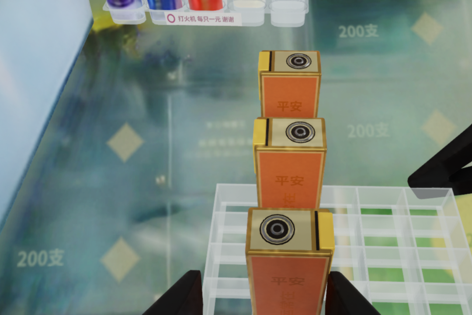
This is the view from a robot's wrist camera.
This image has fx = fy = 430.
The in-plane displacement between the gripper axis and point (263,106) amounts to 0.0 in left and 1.5 in up.
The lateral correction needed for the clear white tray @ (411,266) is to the right.
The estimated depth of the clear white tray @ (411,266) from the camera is 6.5 in.
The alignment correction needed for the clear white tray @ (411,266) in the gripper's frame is 2.2 in right and 1.2 in down.
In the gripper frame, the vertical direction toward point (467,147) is up.
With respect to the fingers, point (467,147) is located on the right.
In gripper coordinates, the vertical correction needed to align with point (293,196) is 0.8 in up.
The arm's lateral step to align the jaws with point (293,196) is 0.3 in right.
